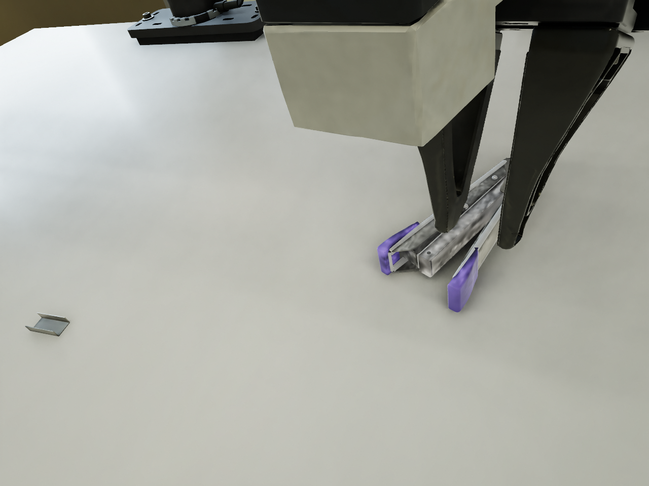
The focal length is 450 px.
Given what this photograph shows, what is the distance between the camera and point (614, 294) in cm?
18.8

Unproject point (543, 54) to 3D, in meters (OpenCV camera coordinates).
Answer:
(0.057, -0.049, 0.116)

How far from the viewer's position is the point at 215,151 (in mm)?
343

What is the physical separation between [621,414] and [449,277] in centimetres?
8.4

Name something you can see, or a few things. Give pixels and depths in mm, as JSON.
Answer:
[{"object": "grey u-shaped channel", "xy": [51, 327], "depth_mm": 243}]

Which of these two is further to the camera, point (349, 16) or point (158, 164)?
point (158, 164)

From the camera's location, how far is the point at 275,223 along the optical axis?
0.268 meters

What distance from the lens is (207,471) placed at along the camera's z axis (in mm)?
171

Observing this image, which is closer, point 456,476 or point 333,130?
point 333,130

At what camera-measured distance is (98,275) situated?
0.268 meters

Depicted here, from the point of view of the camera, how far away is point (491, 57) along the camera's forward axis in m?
0.080

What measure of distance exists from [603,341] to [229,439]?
151mm

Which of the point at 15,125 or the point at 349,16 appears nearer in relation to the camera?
the point at 349,16

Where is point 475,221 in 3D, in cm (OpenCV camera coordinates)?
(7.3, -1.0, 21.7)

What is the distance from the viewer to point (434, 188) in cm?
16.4

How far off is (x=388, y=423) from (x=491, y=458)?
0.121 feet

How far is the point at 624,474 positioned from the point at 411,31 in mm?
155

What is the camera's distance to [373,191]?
27.0cm
